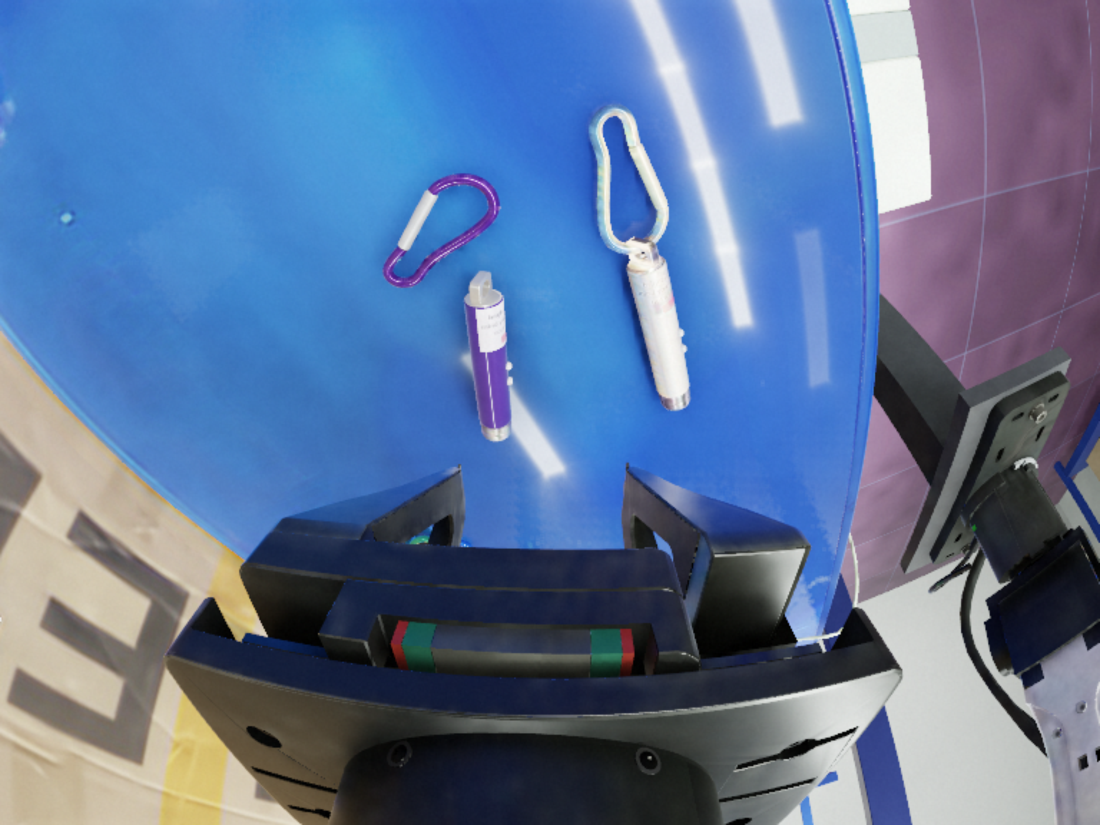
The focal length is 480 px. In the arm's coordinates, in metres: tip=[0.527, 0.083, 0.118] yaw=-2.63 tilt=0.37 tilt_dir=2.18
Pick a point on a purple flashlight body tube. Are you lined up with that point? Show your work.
Purple flashlight body tube: pixel (491, 416)
Spot straight below the gripper: (539, 380)
Error right in the picture ≈ -0.018 m
Error up in the picture ≈ -0.006 m
Picture right, in the arm's axes = (cos(yaw), sin(yaw)) = (cos(-2.63), sin(-2.63)) = (-0.872, -0.490)
Picture up, in the arm's axes = (-sin(yaw), cos(yaw)) = (0.490, -0.872)
Move = error right × picture right + error up × picture up = -0.018 × (-0.872, -0.490) + (-0.006) × (0.490, -0.872) = (0.013, 0.014) m
Target = tip + move = (0.527, 0.083) + (0.013, 0.014) = (0.540, 0.097) m
Distance to move = √(0.013² + 0.014²) = 0.019 m
Lined up (within 0.02 m)? 0.019 < 0.02, so yes
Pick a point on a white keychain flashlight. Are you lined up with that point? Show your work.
White keychain flashlight: pixel (669, 370)
Spot straight below the gripper: (539, 380)
Error right in the picture ≈ 0.047 m
Error up in the picture ≈ 0.014 m
Picture right, in the arm's axes = (cos(yaw), sin(yaw)) = (cos(-2.63), sin(-2.63)) = (-0.872, -0.490)
Picture up, in the arm's axes = (-sin(yaw), cos(yaw)) = (0.490, -0.872)
Move = error right × picture right + error up × picture up = 0.047 × (-0.872, -0.490) + 0.014 × (0.490, -0.872) = (-0.034, -0.035) m
Target = tip + move = (0.527, 0.083) + (-0.034, -0.035) = (0.493, 0.048) m
Distance to move = √((-0.034)² + (-0.035)²) = 0.049 m
Lined up (within 0.02 m)? 0.049 ≥ 0.02, so no
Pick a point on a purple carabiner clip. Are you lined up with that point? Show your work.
Purple carabiner clip: pixel (391, 261)
Spot straight below the gripper: (539, 380)
Error right in the picture ≈ -0.046 m
Error up in the picture ≈ 0.055 m
Picture right, in the arm's axes = (cos(yaw), sin(yaw)) = (cos(-2.63), sin(-2.63)) = (-0.872, -0.490)
Picture up, in the arm's axes = (-sin(yaw), cos(yaw)) = (0.490, -0.872)
Move = error right × picture right + error up × picture up = -0.046 × (-0.872, -0.490) + 0.055 × (0.490, -0.872) = (0.067, -0.025) m
Target = tip + move = (0.527, 0.083) + (0.067, -0.025) = (0.594, 0.058) m
Distance to move = √(0.067² + (-0.025)²) = 0.072 m
Lined up (within 0.02 m)? 0.072 ≥ 0.02, so no
